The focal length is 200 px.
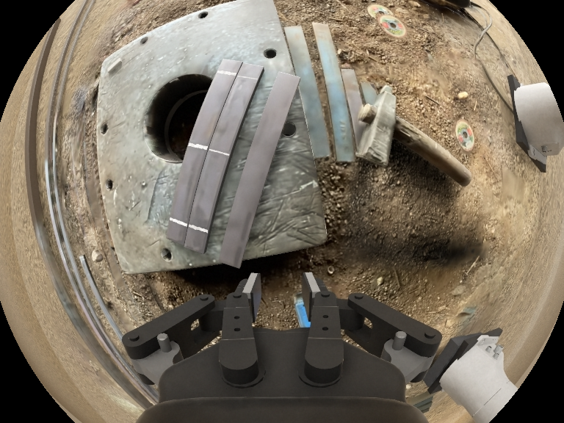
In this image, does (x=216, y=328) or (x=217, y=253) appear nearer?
(x=216, y=328)

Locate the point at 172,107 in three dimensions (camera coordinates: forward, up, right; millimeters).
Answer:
(240, 151, -158)

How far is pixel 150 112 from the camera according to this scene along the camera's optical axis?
202 mm

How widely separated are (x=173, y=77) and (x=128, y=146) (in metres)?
0.103

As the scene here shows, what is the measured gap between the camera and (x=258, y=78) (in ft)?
0.597

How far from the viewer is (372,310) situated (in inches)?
3.36

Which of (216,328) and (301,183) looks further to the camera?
(301,183)

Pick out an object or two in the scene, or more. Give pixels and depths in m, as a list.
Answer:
- long narrow bar [76,315]: 0.322 m
- grey purple metal bar [280,100]: 0.185 m
- hammer [374,134]: 0.228 m
- blue grey flat bar [339,143]: 0.258 m
- long grey bar [64,225]: 0.281 m

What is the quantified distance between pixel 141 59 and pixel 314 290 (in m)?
0.345

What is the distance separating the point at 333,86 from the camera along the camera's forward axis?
0.815 ft

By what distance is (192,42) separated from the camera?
0.591ft

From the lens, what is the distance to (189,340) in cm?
7.9

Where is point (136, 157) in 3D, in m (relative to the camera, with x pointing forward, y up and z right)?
(0.200, 0.066, -0.178)

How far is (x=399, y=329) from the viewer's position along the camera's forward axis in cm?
6.6

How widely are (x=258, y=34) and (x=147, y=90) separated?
0.511 feet

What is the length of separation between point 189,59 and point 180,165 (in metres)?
0.138

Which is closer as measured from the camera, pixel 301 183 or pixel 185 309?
pixel 185 309

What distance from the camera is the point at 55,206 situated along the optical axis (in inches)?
11.42
